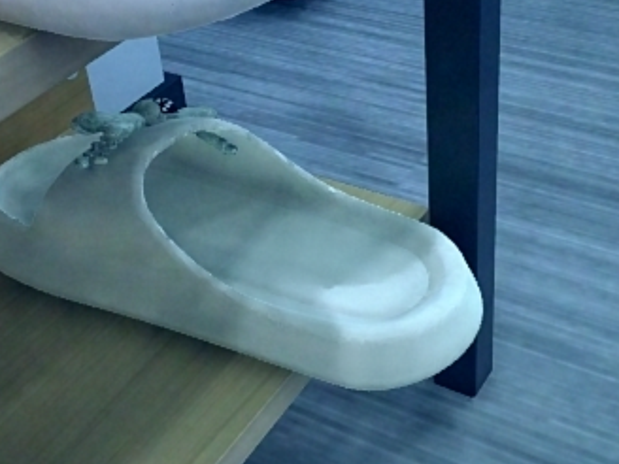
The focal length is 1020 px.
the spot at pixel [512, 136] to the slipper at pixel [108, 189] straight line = 404 mm
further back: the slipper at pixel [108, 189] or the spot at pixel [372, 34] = the spot at pixel [372, 34]
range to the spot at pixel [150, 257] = 437 mm
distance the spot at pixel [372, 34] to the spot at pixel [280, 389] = 543 mm
